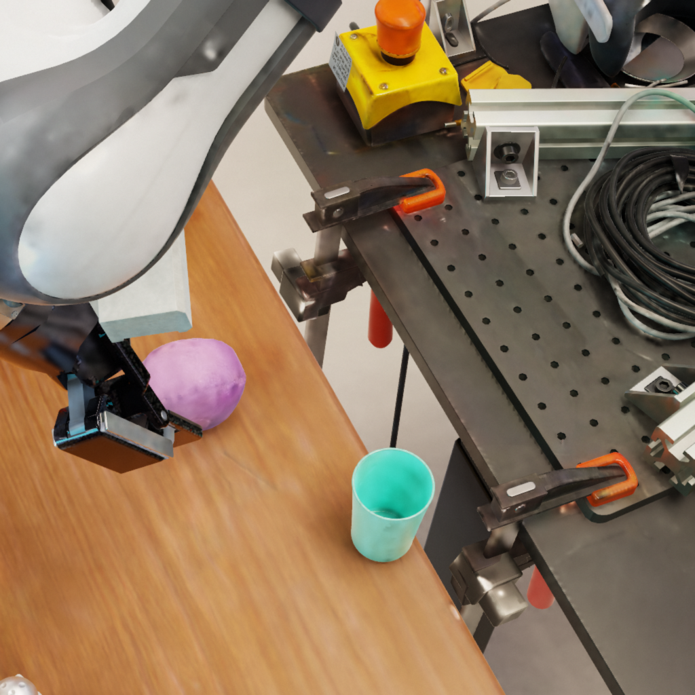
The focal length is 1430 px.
**How distant is the yellow emergency stop box at (x=400, y=51) from the coiled cable at (x=603, y=151), in millimetres?**
About 167 millimeters, straight-line.

**How far back from the lens is the coiled cable at (x=603, y=151), in millimetres?**
It's 1053 millimeters away.

**What's the actual width across the turquoise cup at (x=376, y=533), in millimetres?**
Looks like 46 millimeters.

